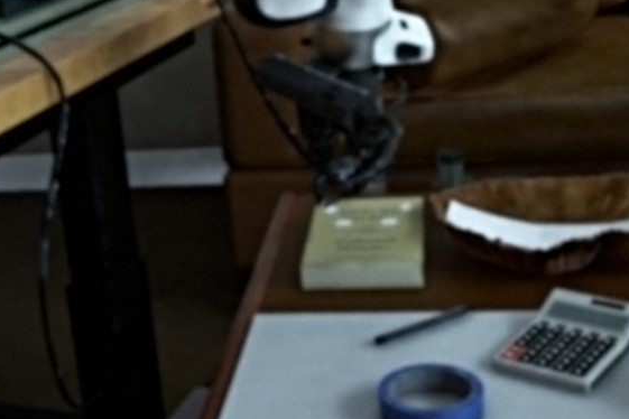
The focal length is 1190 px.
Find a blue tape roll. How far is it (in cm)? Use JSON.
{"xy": [474, 412], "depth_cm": 101.8}
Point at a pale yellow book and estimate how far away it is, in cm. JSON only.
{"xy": [376, 226], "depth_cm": 143.1}
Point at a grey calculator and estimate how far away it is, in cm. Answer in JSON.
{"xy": [558, 345], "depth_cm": 111.6}
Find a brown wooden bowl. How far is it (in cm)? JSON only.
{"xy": [516, 202], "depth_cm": 148.3}
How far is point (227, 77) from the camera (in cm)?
212.8
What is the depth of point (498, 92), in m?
2.04
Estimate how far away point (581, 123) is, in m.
2.02
